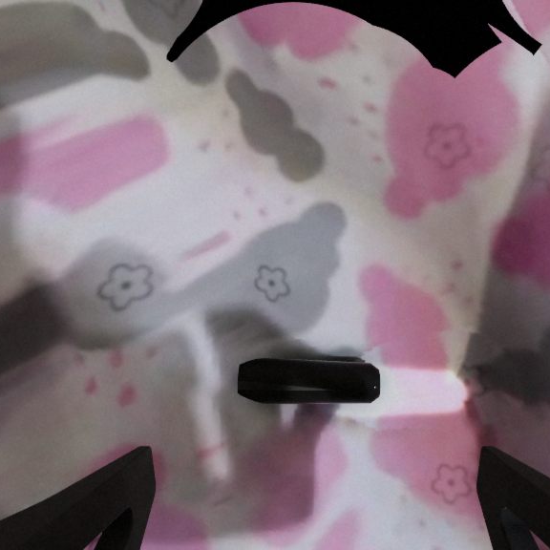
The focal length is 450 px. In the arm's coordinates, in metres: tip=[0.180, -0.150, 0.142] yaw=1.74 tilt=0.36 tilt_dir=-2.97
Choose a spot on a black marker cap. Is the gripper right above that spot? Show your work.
Black marker cap: pixel (278, 381)
Where the gripper would land: (315, 415)
Offset right in the image ≈ -0.014 m
Offset up in the image ≈ 0.016 m
Image right, in the arm's axes = (cos(yaw), sin(yaw)) = (cos(1.74), sin(1.74)) = (-0.168, 0.986)
Image up, in the arm's axes = (-sin(yaw), cos(yaw)) = (-0.986, -0.168)
Move = offset right × image right + offset up × image up = -0.014 × (-0.168, 0.986) + 0.016 × (-0.986, -0.168) = (-0.013, -0.016) m
Goal = tip + move = (0.180, -0.150) + (-0.013, -0.016) = (0.167, -0.166) m
Distance to move = √((-0.013)² + (-0.016)²) = 0.021 m
Lined up (within 0.02 m)? 0.021 ≥ 0.02, so no
